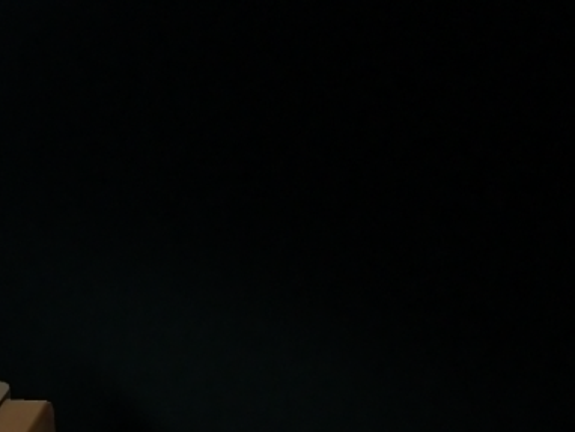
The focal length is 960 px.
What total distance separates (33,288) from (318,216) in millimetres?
29

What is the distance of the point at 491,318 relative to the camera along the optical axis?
2.38 inches

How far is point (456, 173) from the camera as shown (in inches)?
2.41

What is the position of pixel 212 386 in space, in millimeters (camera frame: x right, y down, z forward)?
(-6, 13, 71)

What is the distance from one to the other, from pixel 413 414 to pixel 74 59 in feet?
0.138

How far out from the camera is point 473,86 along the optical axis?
0.200ft

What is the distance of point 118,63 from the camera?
0.079 meters

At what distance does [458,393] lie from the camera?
61mm

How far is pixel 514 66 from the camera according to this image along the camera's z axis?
60 millimetres

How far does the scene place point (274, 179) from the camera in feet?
0.228

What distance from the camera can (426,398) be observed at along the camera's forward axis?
0.061 metres

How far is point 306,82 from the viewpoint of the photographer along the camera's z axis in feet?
0.224

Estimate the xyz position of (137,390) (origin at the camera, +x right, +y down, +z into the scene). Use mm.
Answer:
(-12, 14, 75)

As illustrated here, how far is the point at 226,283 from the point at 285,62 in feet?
0.055

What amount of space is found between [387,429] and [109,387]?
0.025 m

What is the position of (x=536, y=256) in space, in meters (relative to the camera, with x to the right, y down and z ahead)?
(0.016, 0.003, 0.060)
